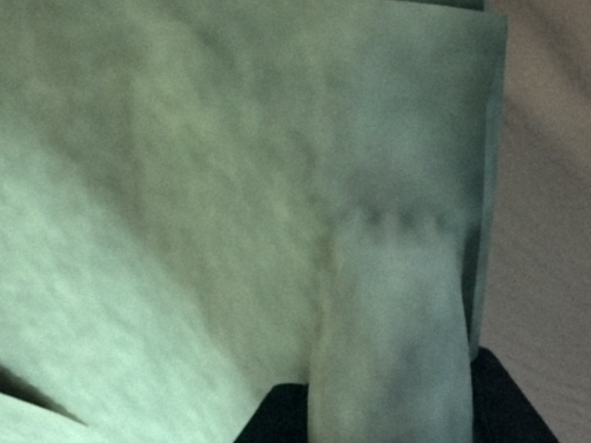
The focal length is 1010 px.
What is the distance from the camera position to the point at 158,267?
114 mm

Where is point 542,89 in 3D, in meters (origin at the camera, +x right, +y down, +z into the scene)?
(0.069, -0.037, 0.278)

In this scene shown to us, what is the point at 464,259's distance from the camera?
80mm

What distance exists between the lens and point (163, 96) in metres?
0.100

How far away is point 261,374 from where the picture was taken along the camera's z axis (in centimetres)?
10.1

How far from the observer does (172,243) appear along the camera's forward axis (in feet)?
0.359

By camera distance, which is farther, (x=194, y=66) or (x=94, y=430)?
(x=94, y=430)

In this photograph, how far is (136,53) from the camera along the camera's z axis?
0.332ft

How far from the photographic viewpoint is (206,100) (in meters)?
0.094

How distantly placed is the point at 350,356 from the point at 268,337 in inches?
1.01

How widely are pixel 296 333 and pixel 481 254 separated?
0.75 inches

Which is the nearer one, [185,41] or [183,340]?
[185,41]

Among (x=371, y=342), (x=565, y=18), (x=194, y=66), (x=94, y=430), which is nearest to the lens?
(x=371, y=342)

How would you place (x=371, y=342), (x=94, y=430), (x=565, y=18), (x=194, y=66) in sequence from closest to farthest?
(x=371, y=342)
(x=194, y=66)
(x=94, y=430)
(x=565, y=18)

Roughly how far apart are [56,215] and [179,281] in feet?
0.071

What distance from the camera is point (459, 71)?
80 mm

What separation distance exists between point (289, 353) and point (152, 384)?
0.038 metres

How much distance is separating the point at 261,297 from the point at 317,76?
24 mm

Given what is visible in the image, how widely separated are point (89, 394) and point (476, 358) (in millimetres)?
66

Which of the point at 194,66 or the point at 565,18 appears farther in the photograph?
the point at 565,18

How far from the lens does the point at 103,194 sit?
0.116 m

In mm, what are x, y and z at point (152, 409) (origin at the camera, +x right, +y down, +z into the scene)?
(-18, 24, 128)

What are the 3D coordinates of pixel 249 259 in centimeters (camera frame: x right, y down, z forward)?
(-0.4, 0.4, 9.6)
